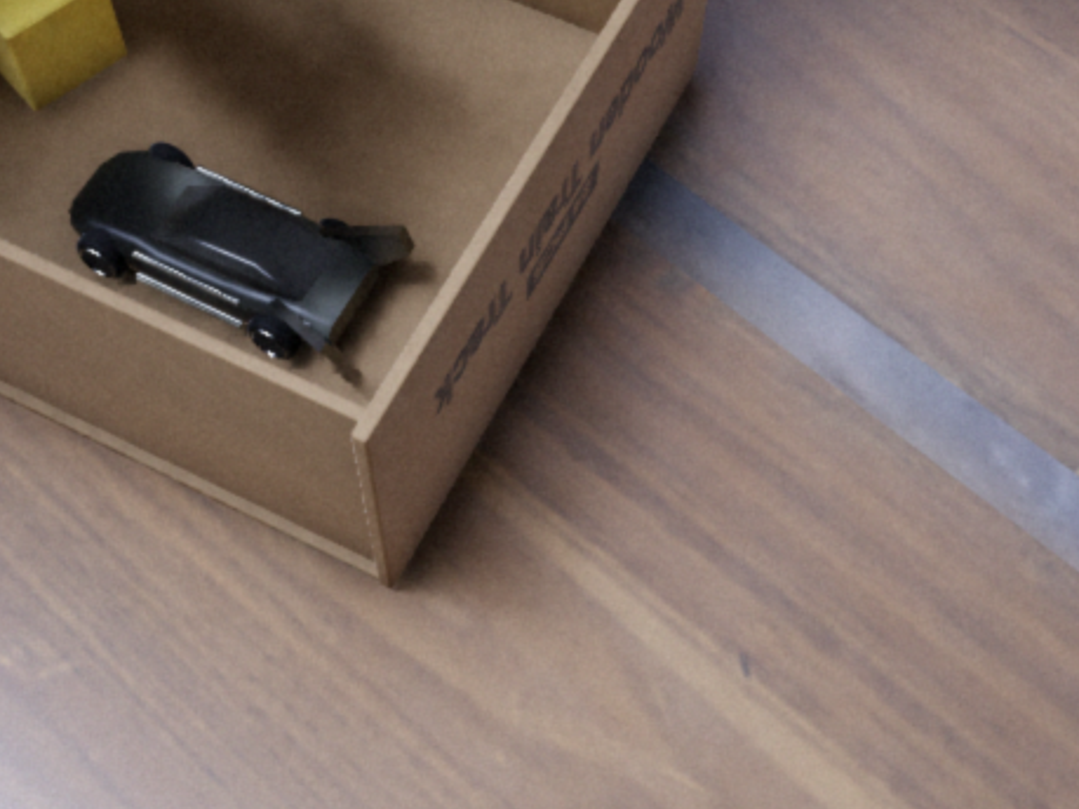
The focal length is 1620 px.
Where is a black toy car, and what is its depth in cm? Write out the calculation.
Location: (219, 219)
Edges: (75, 199), (363, 300)
Size in pixels = sqrt((363 - 75)^2 + (300 - 199)^2) = 305 px
True size ≈ 6.8 cm
Distance from the camera = focal length * true size / size in pixels = 1620 * 6.8 / 305 = 36.1 cm
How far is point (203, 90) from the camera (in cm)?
37.4
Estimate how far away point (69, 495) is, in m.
0.332
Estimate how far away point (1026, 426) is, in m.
0.336
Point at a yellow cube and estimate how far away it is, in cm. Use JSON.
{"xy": [31, 45], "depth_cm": 35.5}
